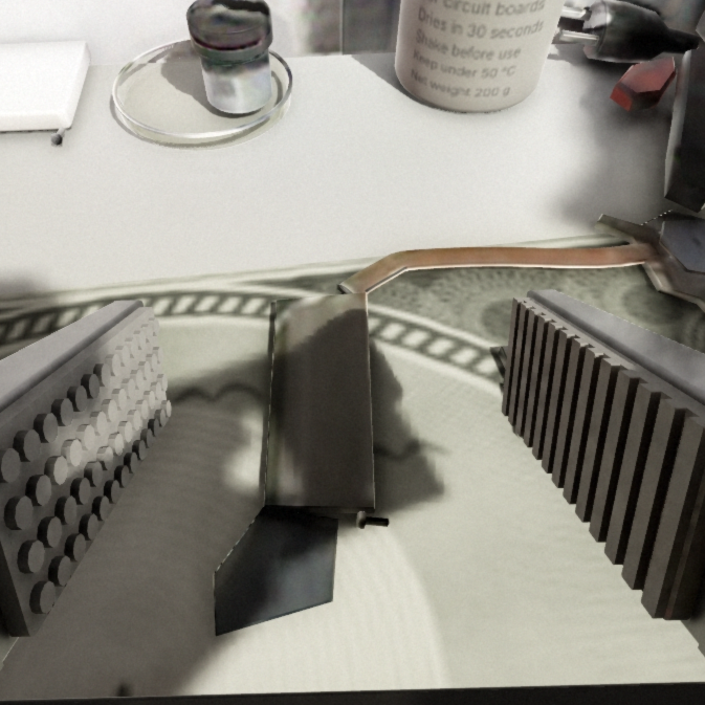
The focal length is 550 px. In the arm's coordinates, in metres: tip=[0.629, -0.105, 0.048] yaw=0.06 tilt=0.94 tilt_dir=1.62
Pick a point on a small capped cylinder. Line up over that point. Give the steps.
Small capped cylinder: pixel (242, 36)
Going straight down, the gripper lands at: (334, 438)
Gap right in the picture: about -0.027 m
Gap up in the picture: about 0.137 m
Picture right, in the arm's axes = (cos(yaw), sin(yaw)) = (cos(0.06), sin(0.06)) = (0.998, 0.060)
Picture up, in the arm's axes = (-sin(yaw), cos(yaw)) = (-0.060, 0.998)
Move = gap right * picture right + gap up * picture up = -0.027 * (0.998, 0.060) + 0.137 * (-0.060, 0.998) = (-0.035, 0.135) m
Target = tip + move = (0.629, -0.105) + (-0.035, 0.135) = (0.594, 0.030) m
Length of the move = sqrt((-0.035)^2 + 0.135^2) = 0.139 m
Lined up before moving (within 0.02 m)? 0.139 >= 0.02, so no
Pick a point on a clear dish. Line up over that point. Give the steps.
Clear dish: pixel (156, 78)
Going straight down, the gripper lands at: (334, 438)
Gap right in the picture: about -0.066 m
Gap up in the picture: about 0.164 m
Picture right, in the arm's axes = (cos(yaw), sin(yaw)) = (cos(0.06), sin(0.06)) = (0.998, 0.060)
Picture up, in the arm's axes = (-sin(yaw), cos(yaw)) = (-0.060, 0.998)
Move = gap right * picture right + gap up * picture up = -0.066 * (0.998, 0.060) + 0.164 * (-0.060, 0.998) = (-0.076, 0.160) m
Target = tip + move = (0.629, -0.105) + (-0.076, 0.160) = (0.553, 0.055) m
Length of the move = sqrt((-0.076)^2 + 0.160^2) = 0.177 m
Lined up before moving (within 0.02 m)? 0.177 >= 0.02, so no
